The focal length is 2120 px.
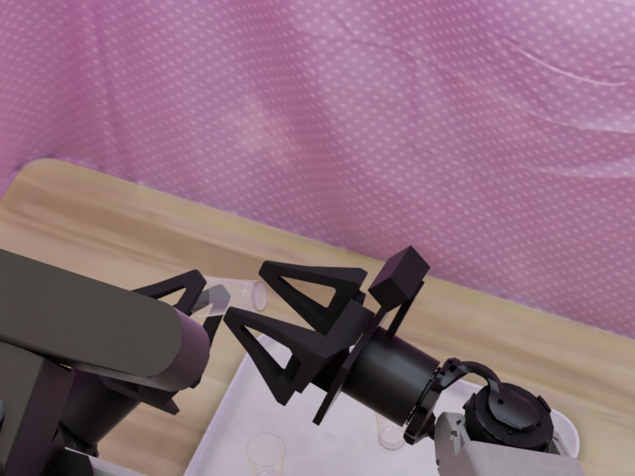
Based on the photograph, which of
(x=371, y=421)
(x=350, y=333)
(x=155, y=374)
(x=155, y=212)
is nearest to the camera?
(x=155, y=374)

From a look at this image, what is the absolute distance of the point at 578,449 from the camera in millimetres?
1818

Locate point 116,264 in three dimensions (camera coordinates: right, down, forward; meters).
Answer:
(-0.187, 0.025, 1.971)

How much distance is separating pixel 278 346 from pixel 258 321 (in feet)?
1.158

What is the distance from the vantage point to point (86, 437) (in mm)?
1621

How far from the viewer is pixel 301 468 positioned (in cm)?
182.7

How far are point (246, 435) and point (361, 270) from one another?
30.4cm

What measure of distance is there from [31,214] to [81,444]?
43.6cm

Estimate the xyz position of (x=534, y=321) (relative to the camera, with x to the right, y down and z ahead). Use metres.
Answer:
(0.197, 0.076, 1.921)

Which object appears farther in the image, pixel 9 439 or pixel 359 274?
pixel 359 274

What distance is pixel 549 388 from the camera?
187.6cm

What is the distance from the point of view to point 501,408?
154.5 cm

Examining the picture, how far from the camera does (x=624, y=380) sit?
187.9 cm

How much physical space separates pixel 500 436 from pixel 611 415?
0.346 meters

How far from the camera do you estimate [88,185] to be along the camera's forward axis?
79.97 inches

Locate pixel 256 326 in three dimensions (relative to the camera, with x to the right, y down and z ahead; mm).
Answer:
(-45, 66, 1560)

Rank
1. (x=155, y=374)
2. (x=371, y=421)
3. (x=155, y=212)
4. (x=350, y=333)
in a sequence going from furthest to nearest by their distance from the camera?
(x=155, y=212) → (x=371, y=421) → (x=350, y=333) → (x=155, y=374)

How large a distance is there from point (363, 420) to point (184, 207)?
29.6 cm

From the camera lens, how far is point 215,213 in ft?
6.582

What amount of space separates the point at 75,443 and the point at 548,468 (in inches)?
14.40

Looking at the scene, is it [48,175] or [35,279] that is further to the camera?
[48,175]

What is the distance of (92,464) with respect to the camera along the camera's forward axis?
88.0 cm

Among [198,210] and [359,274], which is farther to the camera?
[198,210]
